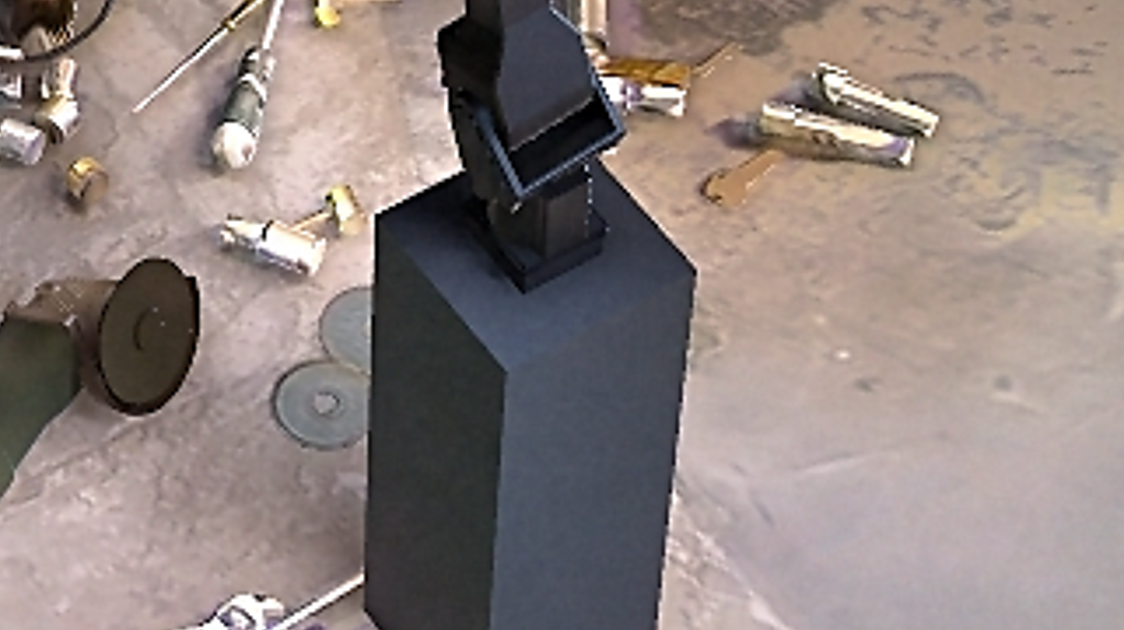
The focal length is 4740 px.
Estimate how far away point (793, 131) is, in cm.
347.9
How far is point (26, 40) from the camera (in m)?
3.520
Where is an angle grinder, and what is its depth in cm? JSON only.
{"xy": [43, 365], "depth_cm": 325.0}
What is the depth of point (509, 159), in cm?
279.7
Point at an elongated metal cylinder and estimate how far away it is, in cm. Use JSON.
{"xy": [768, 117], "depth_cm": 347.7}
